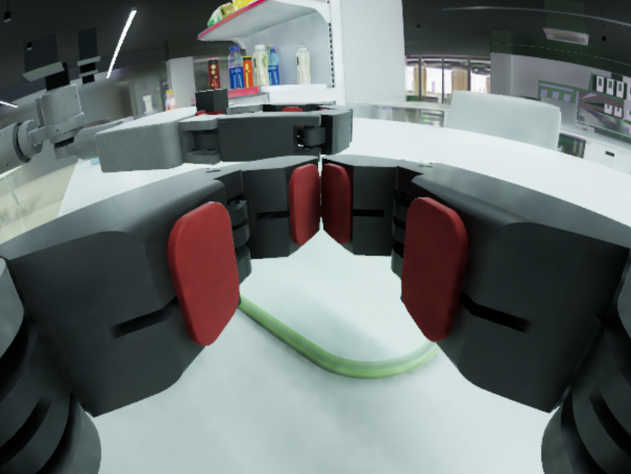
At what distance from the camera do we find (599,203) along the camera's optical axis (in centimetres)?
32.4

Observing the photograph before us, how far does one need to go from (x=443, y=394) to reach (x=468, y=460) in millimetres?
39

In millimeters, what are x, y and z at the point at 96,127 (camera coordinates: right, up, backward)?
(-308, 153, -316)

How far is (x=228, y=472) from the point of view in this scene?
9.6 cm

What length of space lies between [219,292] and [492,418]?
13.6cm

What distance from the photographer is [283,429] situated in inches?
4.57

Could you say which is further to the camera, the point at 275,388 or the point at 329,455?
the point at 275,388

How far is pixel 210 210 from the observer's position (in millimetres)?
69

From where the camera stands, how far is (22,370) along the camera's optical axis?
2.6 centimetres

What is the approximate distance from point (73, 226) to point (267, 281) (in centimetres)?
16.7

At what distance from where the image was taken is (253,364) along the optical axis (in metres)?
0.152

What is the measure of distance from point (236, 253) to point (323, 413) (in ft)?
0.280

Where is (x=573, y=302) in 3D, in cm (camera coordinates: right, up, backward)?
(4.7, -1.2, -3.8)

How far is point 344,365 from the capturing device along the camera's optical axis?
0.462 feet

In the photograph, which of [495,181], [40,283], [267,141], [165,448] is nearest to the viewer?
[40,283]

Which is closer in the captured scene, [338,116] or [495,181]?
[495,181]

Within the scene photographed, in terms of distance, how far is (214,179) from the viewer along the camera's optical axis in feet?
0.283

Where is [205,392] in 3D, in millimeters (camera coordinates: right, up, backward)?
(-58, -82, -134)

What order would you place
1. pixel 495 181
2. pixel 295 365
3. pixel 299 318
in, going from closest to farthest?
1. pixel 495 181
2. pixel 295 365
3. pixel 299 318

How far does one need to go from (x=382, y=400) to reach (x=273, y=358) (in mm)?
64

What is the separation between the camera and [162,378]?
57 millimetres

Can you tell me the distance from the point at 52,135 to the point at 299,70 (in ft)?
3.503
